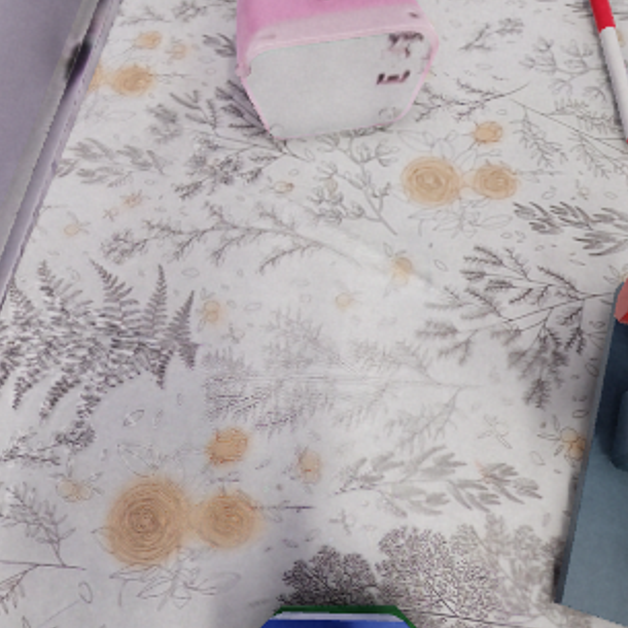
- Estimate depth: the surface at [289, 62].
- 359mm
- Is distance camera to the surface at [29, 103] smaller than 600mm? True or false?
- true
- distance from the surface at [29, 103] to the surface at [147, 612]?
- 382mm
- What's the camera's distance to the surface at [11, 614]?
- 303mm
- If I'm looking through this camera, how far away is the surface at [351, 447]?
- 330mm
- Find the distance between the surface at [147, 612] and the camera.
- 300mm
